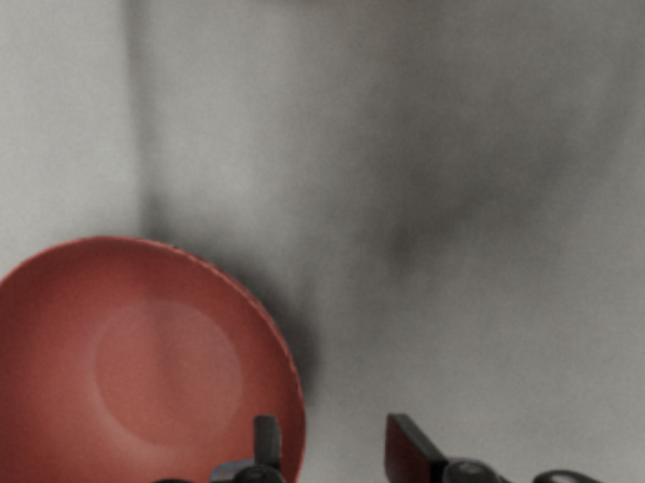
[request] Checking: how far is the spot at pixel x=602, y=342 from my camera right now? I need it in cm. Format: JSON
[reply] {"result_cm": 27.4}
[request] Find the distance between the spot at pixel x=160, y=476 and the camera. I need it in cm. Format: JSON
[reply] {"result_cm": 27.6}
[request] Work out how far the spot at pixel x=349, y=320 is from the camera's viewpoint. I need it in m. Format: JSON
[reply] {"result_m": 0.278}
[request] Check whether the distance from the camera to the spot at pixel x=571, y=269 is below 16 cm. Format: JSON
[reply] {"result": false}
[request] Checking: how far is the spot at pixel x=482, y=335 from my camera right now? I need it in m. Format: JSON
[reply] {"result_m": 0.276}
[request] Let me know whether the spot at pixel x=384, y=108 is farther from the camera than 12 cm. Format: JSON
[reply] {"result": true}
